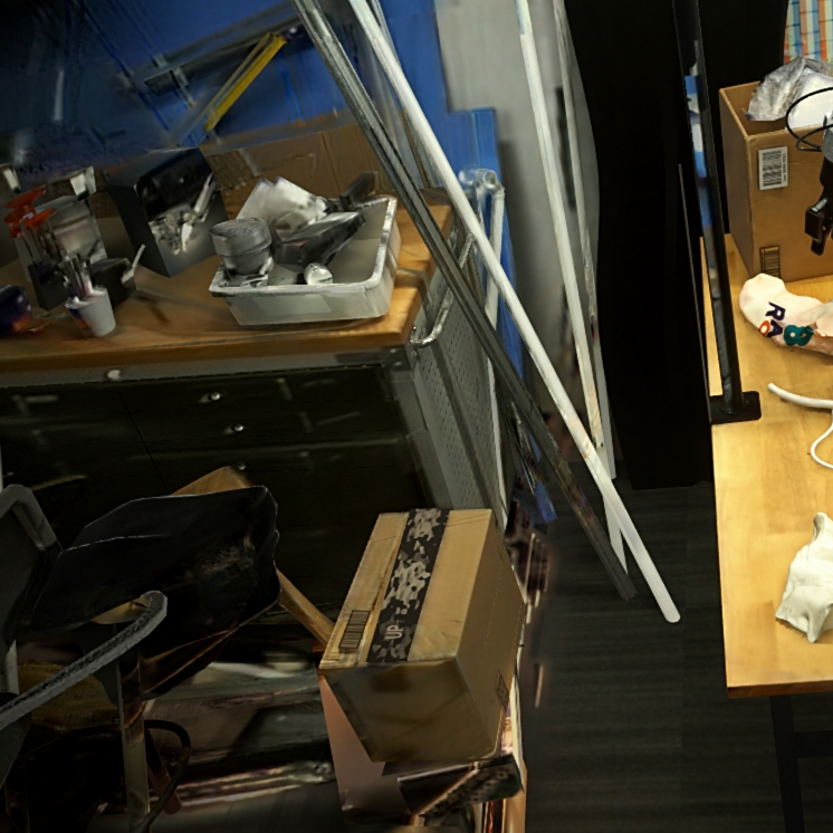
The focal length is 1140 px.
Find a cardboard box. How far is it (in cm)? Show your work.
Position in the image: (412, 635)
Opposite edges: (399, 761), (447, 508)
Apparent size = √((447 − 399)² + (761 − 508)²) = 258 px
Physical size ≈ 41.8 cm
Depth = focal length × physical size ÷ apparent size = 1140 × 41.8 ÷ 258 = 184.7 cm
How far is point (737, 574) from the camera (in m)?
1.616
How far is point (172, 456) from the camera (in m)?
2.465
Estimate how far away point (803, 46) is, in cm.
241.4
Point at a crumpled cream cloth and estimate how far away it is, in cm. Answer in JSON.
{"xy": [796, 314], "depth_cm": 206.7}
